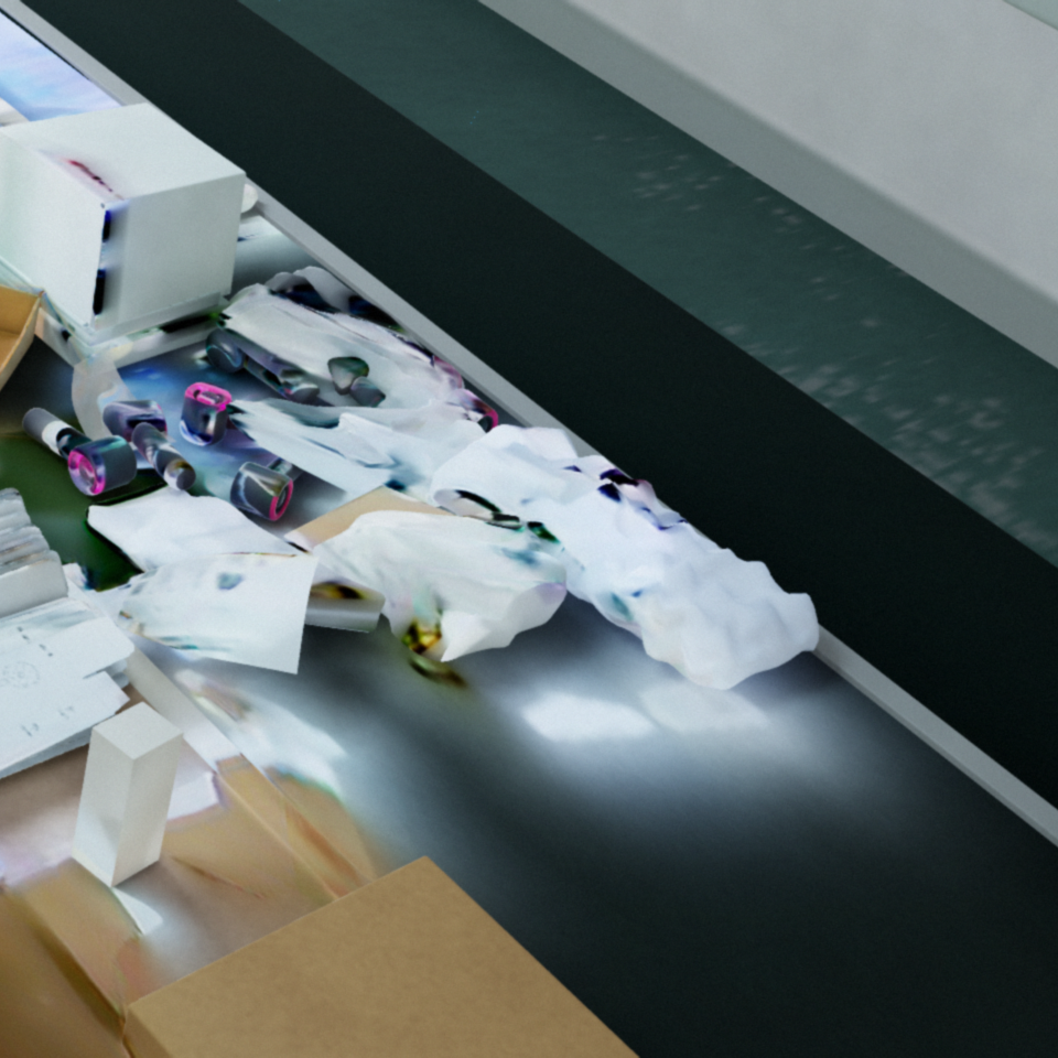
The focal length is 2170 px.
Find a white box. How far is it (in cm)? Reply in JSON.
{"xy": [120, 766], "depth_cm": 190.4}
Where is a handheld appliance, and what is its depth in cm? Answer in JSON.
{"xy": [116, 459], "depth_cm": 245.3}
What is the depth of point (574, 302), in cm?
308.5
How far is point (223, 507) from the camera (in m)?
2.40
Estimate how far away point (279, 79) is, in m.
3.46
